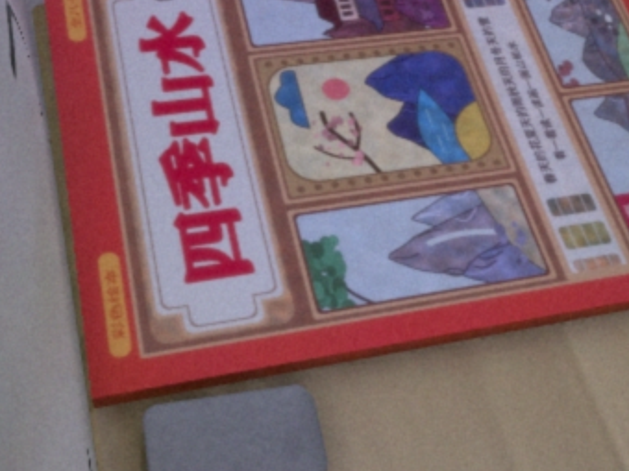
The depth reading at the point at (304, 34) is 0.29 metres.
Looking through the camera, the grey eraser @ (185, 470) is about 0.22 metres away.
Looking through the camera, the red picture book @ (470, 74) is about 0.29 metres away.
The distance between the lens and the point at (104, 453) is 0.23 metres.
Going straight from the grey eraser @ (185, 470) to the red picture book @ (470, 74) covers 0.15 metres.
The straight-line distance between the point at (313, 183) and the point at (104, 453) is 0.09 metres.
